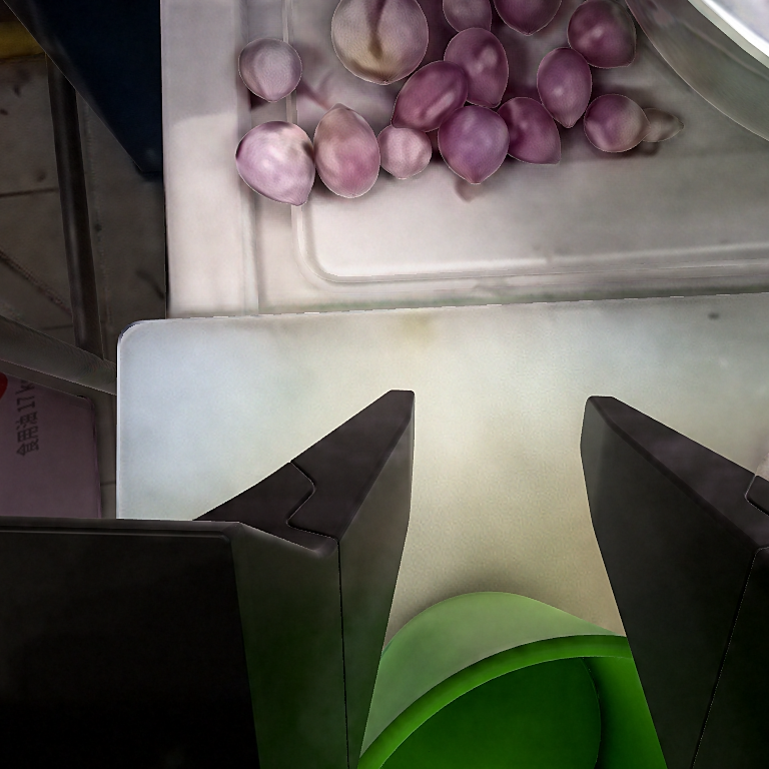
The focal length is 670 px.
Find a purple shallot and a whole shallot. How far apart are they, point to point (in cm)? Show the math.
Purple shallot: pixel (274, 151), depth ≈ 22.8 cm
Whole shallot: pixel (470, 47), depth ≈ 24.1 cm
Gap in the image plane ≈ 7.8 cm
Depth gap = 24.1 − 22.8 = 1.3 cm
Total distance = √(gap in the image plane² + depth gap²) = √(7.8² + 1.3²) = 7.9 cm
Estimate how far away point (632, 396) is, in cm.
23.7
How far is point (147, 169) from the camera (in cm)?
87.6
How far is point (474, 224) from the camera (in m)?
0.255
